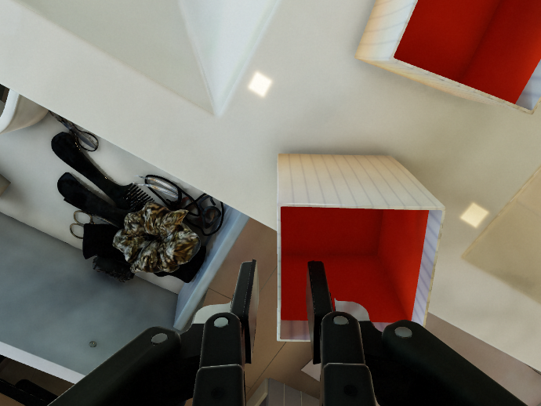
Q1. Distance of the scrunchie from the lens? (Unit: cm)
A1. 49.3 cm

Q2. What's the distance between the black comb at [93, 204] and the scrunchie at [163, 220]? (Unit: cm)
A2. 11.7 cm

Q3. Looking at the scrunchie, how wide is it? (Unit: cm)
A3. 8.7 cm

